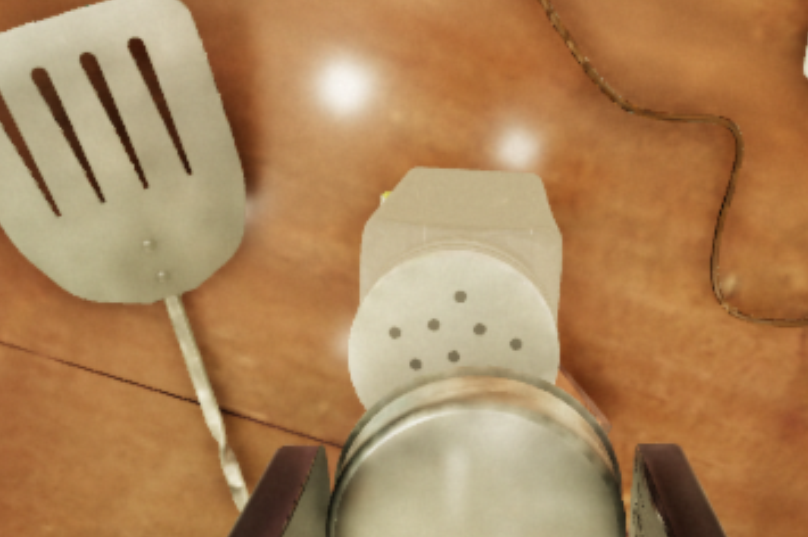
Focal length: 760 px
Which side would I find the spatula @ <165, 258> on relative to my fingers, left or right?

left

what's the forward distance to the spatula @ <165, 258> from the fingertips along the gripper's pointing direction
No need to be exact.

12 cm

